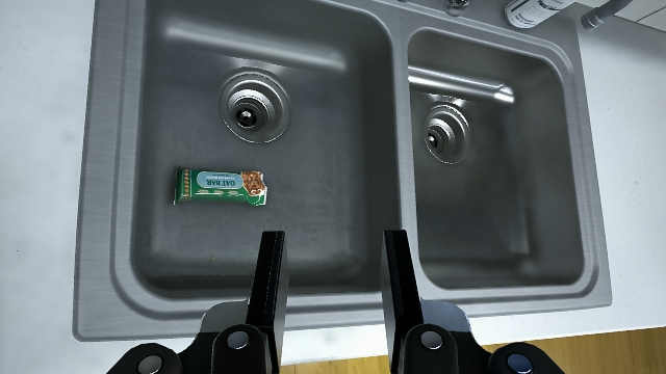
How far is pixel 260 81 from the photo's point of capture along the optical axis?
0.759m

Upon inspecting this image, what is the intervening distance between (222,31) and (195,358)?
0.686m

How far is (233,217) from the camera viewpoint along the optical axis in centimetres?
69.1

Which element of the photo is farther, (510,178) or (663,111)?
(663,111)

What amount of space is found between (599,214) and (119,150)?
0.790 metres

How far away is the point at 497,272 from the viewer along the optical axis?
0.873m

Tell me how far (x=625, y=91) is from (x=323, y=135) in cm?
64.7

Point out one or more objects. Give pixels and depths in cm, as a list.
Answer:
- green snack packet (202,190): 65.6 cm
- faucet spout (610,8): 57.6 cm

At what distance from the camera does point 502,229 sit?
2.998 ft

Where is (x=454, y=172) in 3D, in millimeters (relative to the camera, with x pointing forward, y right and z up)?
(893, 229, 27)

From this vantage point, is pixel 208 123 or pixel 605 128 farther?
pixel 605 128

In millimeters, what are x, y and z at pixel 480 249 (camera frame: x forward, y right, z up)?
(880, 274, -117)

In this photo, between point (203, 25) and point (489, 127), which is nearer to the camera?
point (203, 25)

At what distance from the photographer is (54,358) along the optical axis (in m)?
0.461

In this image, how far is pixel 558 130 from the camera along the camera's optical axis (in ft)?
2.909

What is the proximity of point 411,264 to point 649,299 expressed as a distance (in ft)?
3.108

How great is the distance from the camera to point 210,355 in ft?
0.364

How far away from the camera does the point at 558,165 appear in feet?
2.890
